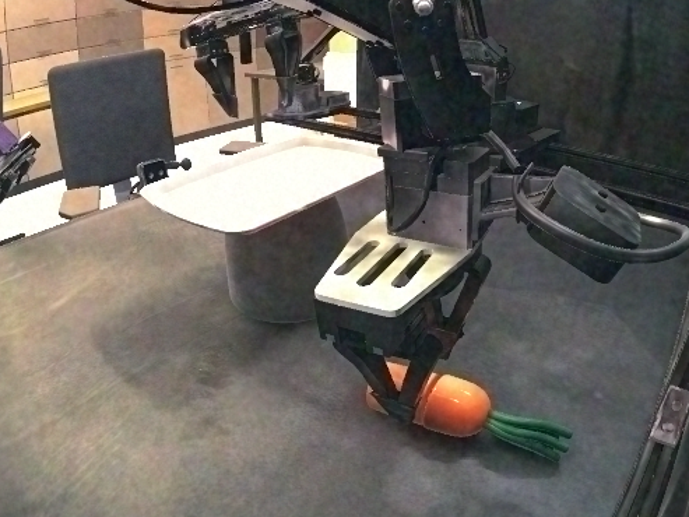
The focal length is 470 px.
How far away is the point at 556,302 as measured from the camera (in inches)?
16.16

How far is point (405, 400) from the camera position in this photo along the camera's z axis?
250 millimetres

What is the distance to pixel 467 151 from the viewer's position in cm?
21.6

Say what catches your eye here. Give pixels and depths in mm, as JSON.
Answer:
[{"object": "carrot", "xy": [443, 405], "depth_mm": 274}, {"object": "tray", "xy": [312, 171], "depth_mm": 425}]

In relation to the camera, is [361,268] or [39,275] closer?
[361,268]

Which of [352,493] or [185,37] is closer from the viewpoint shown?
[352,493]

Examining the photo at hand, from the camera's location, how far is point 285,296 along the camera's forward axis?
40.0cm

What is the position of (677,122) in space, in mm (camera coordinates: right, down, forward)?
(579, -229, 649)

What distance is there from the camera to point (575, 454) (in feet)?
0.85

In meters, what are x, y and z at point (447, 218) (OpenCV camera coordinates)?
(0.049, -0.019, 0.219)

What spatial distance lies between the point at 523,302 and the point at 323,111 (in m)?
0.82

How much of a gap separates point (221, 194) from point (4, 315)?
296mm

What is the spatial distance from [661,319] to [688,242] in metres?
0.27

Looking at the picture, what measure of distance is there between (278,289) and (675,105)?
0.73m

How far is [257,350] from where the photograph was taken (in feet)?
1.25

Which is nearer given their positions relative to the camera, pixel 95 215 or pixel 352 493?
pixel 352 493

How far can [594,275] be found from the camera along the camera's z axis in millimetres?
182

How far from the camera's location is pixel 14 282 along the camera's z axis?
478 mm
